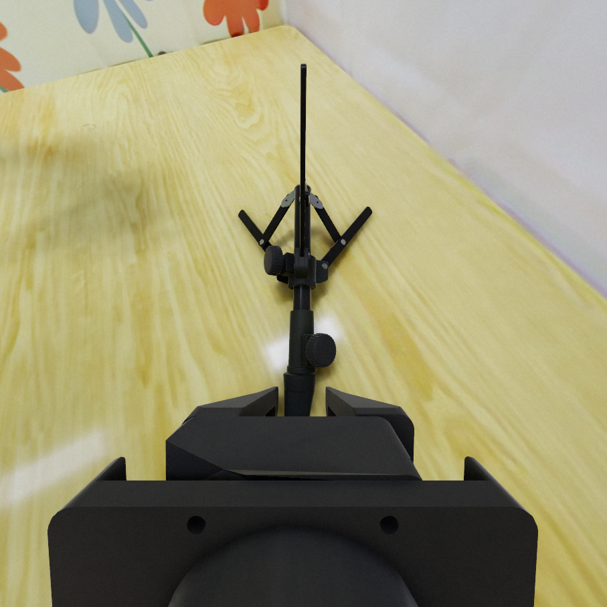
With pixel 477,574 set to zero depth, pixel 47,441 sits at 0.121 m.
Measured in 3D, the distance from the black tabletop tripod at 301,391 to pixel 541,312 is 0.217 m.
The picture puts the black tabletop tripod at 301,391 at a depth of 0.149 m.
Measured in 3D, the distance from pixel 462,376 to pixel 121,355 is 0.282 m.
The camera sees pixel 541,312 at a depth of 0.181 m.
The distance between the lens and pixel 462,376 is 0.168 m.
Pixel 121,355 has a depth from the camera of 0.188 m.
